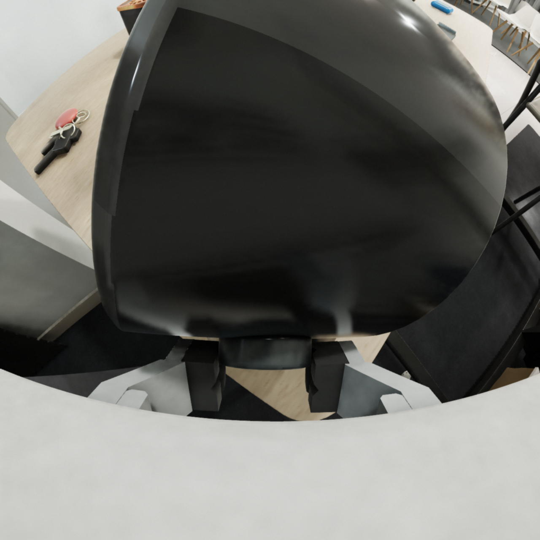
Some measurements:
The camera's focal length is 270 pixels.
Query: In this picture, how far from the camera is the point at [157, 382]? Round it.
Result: Roughly 6 cm
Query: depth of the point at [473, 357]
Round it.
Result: Roughly 88 cm
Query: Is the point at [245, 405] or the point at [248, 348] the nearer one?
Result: The point at [248, 348]
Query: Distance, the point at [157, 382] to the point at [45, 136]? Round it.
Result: Roughly 46 cm
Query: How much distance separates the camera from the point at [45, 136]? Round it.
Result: Roughly 29 cm
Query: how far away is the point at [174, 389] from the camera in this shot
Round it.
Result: Roughly 7 cm
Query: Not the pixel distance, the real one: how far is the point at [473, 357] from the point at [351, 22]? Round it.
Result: Roughly 127 cm
